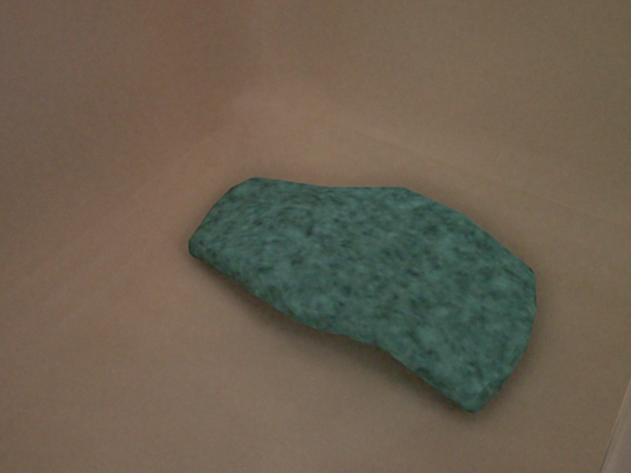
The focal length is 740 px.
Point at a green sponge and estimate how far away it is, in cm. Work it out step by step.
Position in the image: (402, 239)
Edge pixels: (229, 189), (527, 345)
Size in the image = √((527 − 229)² + (345 − 189)²) = 336 px
True size ≈ 9.5 cm
Distance from the camera = focal length × true size / size in the image = 740 × 9.5 / 336 = 20.9 cm
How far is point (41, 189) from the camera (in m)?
0.20
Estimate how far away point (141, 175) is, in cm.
22.9
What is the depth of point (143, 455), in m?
0.17
